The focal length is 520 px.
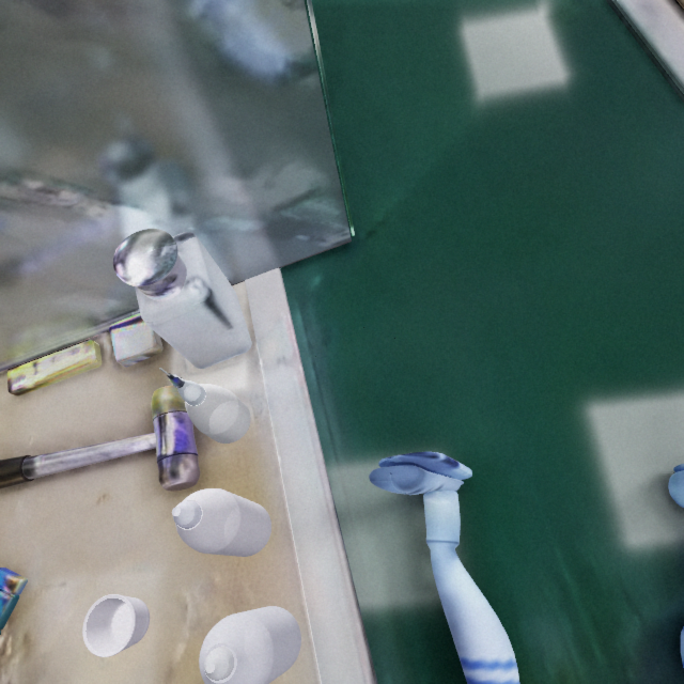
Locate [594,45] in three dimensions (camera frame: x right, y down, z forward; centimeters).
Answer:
(26.1, -30.7, 54.0)

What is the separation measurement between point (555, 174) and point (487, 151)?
6.7cm

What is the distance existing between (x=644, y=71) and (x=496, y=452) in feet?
1.365

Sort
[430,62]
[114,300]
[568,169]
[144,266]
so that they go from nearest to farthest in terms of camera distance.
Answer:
[144,266]
[114,300]
[568,169]
[430,62]

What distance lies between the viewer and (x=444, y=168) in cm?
50.4

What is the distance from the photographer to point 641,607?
1.112 ft

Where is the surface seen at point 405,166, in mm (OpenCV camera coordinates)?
(62, -173, 512)

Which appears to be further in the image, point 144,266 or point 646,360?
point 646,360

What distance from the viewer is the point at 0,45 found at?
252 millimetres

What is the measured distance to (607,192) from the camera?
46.7 cm

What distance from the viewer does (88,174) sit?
329mm

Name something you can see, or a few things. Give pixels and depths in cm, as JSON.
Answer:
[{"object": "hammer", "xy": [171, 431], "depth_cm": 39.7}, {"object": "figure legs", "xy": [468, 625], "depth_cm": 30.8}, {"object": "dispenser bottle", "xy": [210, 328], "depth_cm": 39.2}, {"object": "small white container", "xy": [109, 622], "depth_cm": 37.2}, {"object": "white squeeze bottle", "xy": [233, 531], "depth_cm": 31.2}]

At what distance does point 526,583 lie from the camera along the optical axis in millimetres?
354

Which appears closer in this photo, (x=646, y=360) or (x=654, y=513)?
(x=654, y=513)

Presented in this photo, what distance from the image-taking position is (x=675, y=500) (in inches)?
13.71

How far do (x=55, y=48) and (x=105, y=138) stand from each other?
2.22 inches

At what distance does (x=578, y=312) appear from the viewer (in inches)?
16.76

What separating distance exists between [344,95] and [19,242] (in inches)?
14.27
